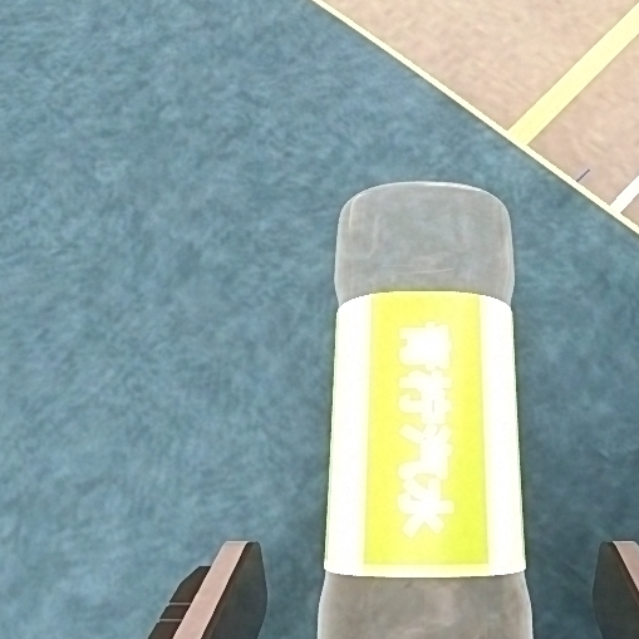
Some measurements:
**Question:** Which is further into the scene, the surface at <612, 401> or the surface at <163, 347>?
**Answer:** Probably the surface at <163, 347>.

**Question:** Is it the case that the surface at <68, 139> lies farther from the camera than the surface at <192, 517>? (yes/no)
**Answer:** yes

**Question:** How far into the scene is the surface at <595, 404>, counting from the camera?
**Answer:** Close to 164 millimeters.

